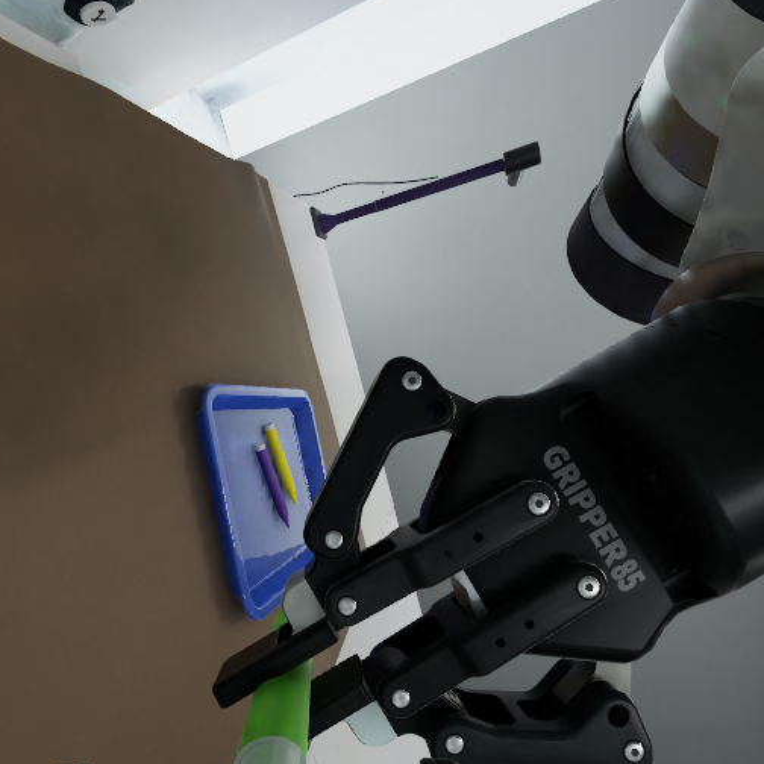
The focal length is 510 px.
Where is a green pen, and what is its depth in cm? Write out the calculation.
Position in the image: (270, 701)
Opposite edges: (250, 704), (309, 709)
Size in pixels = √((309 − 250)² + (709 − 704)²) = 59 px
Real size ≈ 1.5 cm
Distance from the camera = focal length × real size / size in pixels = 510 × 1.5 / 59 = 13.0 cm
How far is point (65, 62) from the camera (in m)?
0.483
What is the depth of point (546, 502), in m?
0.134
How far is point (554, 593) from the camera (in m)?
0.134
